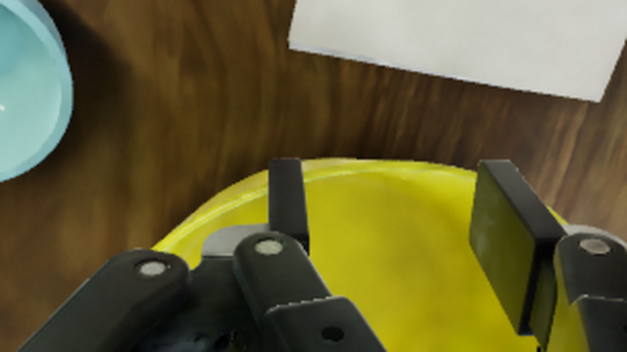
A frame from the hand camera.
[request] I wonder if the surface at (556, 103) is further away from the camera than the surface at (316, 324). Yes or no?
[reply] yes
[request] Looking at this photo, what's the depth of the surface at (511, 13), in cm? Answer in a sentence.
[reply] From the lens, the surface at (511, 13) is about 25.2 cm away.
[request] Estimate how far from the lens the surface at (207, 29) is. I need it in cm. Answer in a sentence.
[reply] The distance from the camera to the surface at (207, 29) is 23.6 cm.
[request] The surface at (121, 115) is how far from the camera, in cm? Answer in a sentence.
[reply] From the lens, the surface at (121, 115) is about 24.3 cm away.
[request] The surface at (316, 324) to the surface at (19, 211), how far, in cm? Answer in a sentence.
[reply] Between the surface at (316, 324) and the surface at (19, 211), the distance is 18.2 cm.
[request] What's the length of the vector from the surface at (556, 103) to the surface at (121, 115), in cm? Answer in a sentence.
[reply] In the real scene, the surface at (556, 103) and the surface at (121, 115) are separated by 15.4 cm, point to point.
[request] Is the surface at (191, 60) less than 50 cm from the camera? Yes or no?
[reply] yes
[request] The surface at (207, 29) and the surface at (511, 13): distance, in cm? Answer in a sentence.
[reply] The distance from the surface at (207, 29) to the surface at (511, 13) is 10.0 cm.
